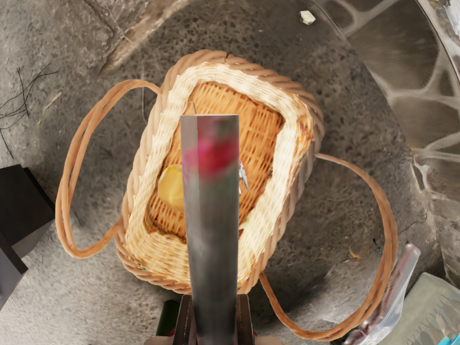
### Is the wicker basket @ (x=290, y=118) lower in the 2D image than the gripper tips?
No

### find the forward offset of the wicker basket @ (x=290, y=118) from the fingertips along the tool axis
Roughly 18.0 cm

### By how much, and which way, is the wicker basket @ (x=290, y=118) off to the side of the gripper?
Right 8.3 cm

